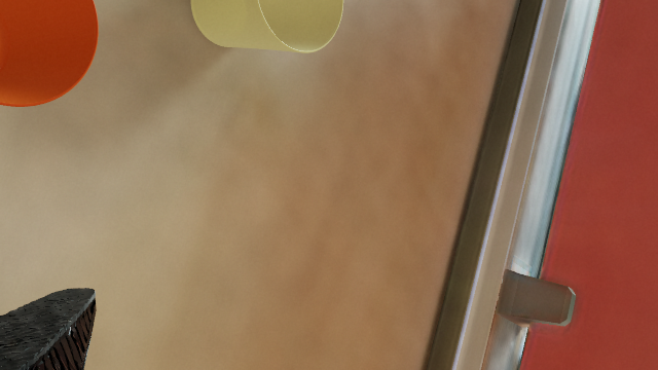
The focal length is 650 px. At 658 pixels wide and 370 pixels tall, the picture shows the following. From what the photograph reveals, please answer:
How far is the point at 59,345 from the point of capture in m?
0.15

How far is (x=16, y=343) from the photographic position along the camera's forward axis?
0.470 feet

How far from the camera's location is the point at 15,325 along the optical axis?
0.15 meters

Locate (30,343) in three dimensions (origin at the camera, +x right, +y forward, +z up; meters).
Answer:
(-0.067, 0.144, -0.035)

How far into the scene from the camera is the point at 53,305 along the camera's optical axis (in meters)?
0.17

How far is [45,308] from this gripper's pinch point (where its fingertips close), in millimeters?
60

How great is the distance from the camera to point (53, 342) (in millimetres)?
147

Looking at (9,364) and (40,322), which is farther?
(40,322)

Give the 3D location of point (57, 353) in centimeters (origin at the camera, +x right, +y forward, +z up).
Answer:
(-6.3, 14.9, -3.9)

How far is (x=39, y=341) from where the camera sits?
0.14 meters

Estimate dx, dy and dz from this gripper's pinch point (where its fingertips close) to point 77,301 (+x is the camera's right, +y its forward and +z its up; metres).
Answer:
(0.004, -0.025, -0.050)

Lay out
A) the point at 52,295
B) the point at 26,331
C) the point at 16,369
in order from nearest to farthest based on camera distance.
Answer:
the point at 16,369, the point at 26,331, the point at 52,295

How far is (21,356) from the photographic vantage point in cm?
13.8

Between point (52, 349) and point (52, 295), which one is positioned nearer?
point (52, 349)

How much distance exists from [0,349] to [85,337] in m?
0.03

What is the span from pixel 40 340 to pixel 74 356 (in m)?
0.01

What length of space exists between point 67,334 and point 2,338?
0.01 meters

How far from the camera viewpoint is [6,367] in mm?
132

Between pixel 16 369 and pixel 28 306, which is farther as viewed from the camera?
pixel 28 306

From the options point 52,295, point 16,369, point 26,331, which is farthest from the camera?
point 52,295

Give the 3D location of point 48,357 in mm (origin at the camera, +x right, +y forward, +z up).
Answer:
(-62, 143, -38)

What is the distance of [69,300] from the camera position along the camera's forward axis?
0.567ft
